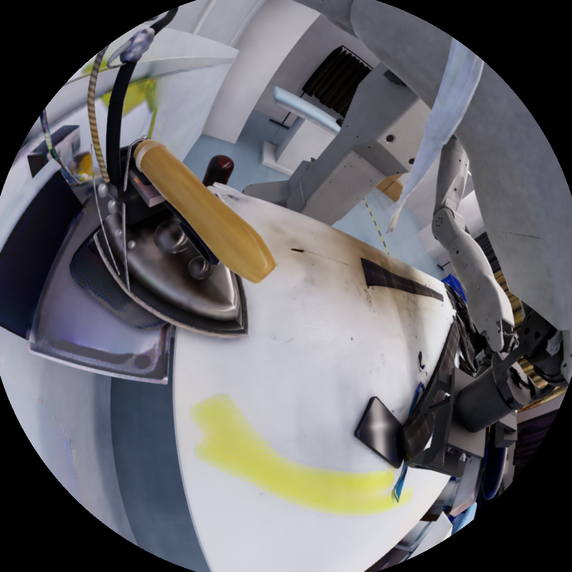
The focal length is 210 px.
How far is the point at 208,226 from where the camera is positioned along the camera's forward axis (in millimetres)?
128

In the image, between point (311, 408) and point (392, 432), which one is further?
point (392, 432)

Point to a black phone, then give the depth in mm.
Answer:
[375, 430], 244 mm

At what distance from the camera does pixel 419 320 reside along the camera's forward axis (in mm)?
490

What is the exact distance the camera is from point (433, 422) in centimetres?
28.8

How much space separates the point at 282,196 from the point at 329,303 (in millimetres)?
768

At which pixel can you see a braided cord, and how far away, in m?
[99,161], 0.106 m

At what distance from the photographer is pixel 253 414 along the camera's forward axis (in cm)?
19.1

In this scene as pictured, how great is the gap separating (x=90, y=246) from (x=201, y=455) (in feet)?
0.85

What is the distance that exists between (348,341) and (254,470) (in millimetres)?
231

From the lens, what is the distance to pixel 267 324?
0.829 ft

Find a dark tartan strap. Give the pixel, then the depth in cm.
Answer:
(372,277), 43.4 cm

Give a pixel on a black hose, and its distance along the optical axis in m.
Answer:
(112, 133), 0.099 m

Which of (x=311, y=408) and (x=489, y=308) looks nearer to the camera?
(x=311, y=408)

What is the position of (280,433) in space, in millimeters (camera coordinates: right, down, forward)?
(-7, 167, 193)

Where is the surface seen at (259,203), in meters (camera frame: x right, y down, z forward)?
(-0.048, -0.149, 0.352)

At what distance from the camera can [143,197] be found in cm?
14.5

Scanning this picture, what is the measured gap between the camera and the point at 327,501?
0.534ft

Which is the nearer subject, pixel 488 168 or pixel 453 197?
pixel 488 168

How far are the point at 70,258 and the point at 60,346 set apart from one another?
0.340 feet

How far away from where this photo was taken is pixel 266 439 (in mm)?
182

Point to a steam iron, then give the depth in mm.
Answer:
(171, 266), 178 mm
